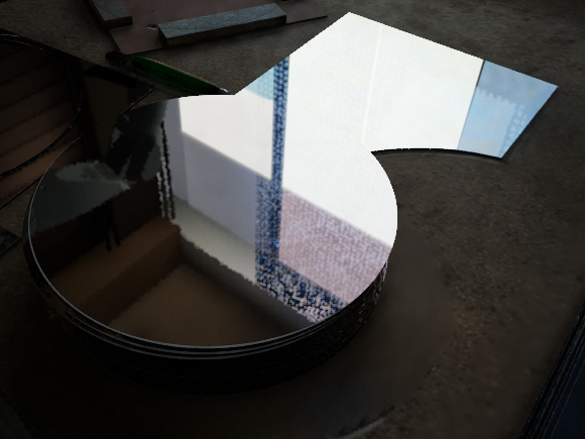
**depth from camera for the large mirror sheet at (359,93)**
It's roughly 77.8cm from the lens.

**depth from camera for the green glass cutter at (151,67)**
It's roughly 77.1cm from the lens.

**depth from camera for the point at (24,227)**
It's roughly 50.3cm from the lens.

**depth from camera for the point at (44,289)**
It's roughly 46.0cm from the lens.

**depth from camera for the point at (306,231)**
It's roughly 50.9cm from the lens.

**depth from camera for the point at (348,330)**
It's roughly 49.3cm from the lens.

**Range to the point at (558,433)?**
That's 40.4cm.

